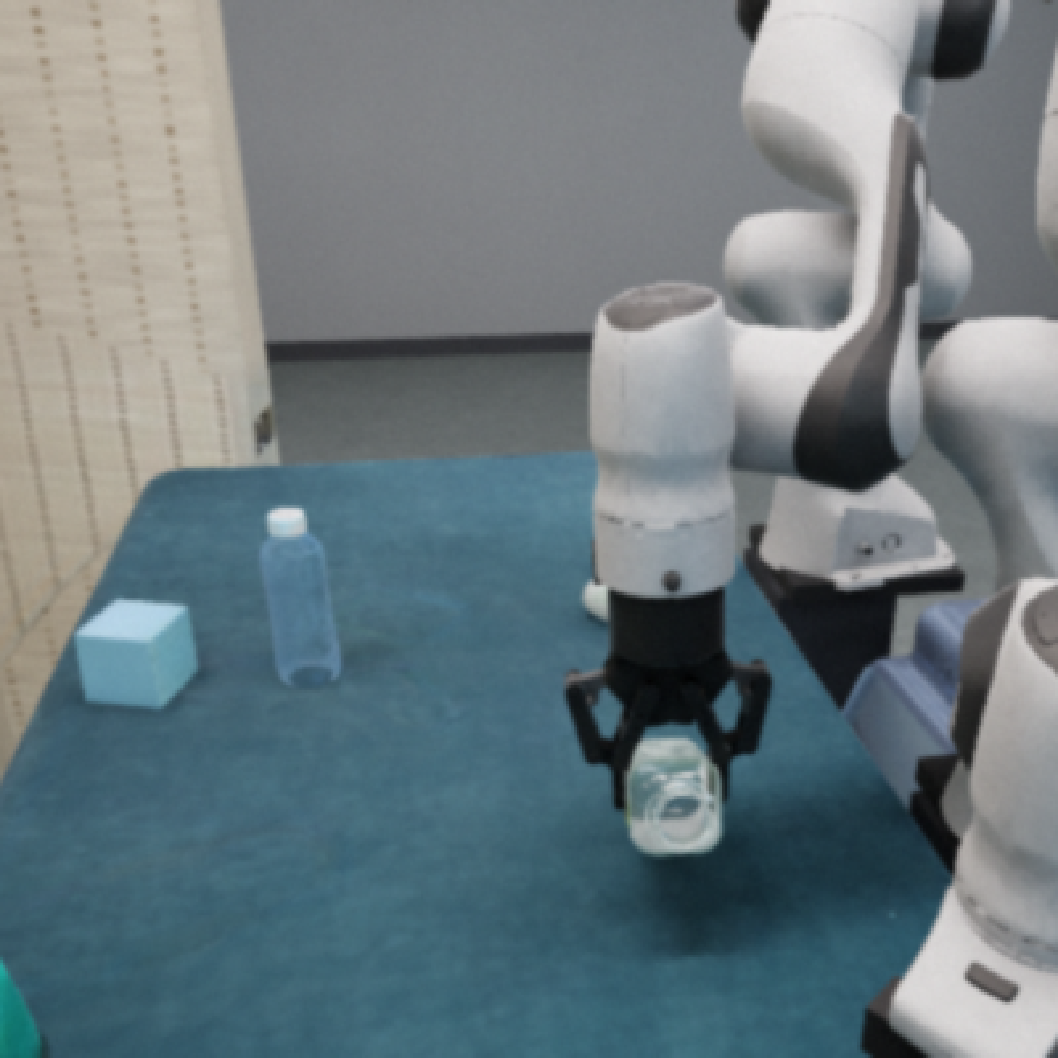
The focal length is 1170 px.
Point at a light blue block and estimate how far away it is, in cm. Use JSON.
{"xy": [109, 646], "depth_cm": 102.3}
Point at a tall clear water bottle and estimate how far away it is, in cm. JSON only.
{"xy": [297, 609], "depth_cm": 104.6}
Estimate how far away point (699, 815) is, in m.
0.85
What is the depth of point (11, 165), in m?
1.50
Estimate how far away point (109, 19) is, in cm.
144.5
